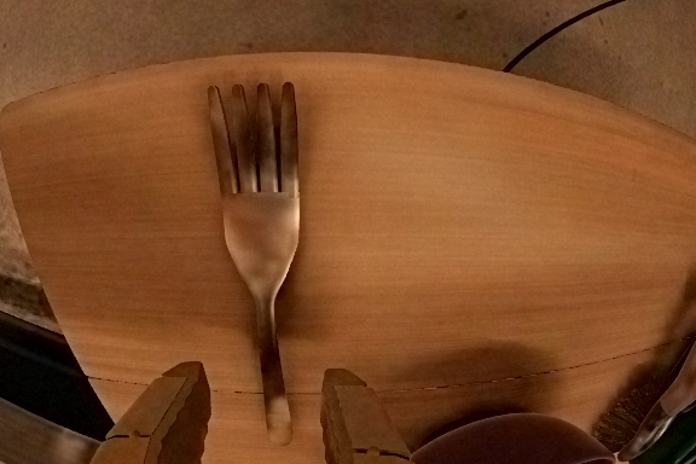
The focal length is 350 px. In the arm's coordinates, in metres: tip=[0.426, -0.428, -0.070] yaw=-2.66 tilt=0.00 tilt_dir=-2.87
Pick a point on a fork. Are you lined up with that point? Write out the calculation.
Fork: at (270, 227)
Spot straight below the gripper: (267, 354)
Offset right in the image: about 0.003 m
Offset up in the image: about 0.049 m
Image right, in the arm's axes = (cos(yaw), sin(yaw)) = (cos(-2.66), sin(-2.66)) = (-0.886, -0.463)
Image up, in the arm's axes = (-sin(yaw), cos(yaw)) = (0.463, -0.886)
Move = offset right * image right + offset up * image up = 0.003 * (-0.886, -0.463) + 0.049 * (0.463, -0.886) = (0.020, -0.045) m
Target = tip + move = (0.426, -0.428) + (0.020, -0.045) = (0.446, -0.473) m
Length of the move = sqrt(0.020^2 + (-0.045)^2) = 0.049 m
Lined up (within 0.02 m)? 0.049 >= 0.02, so no
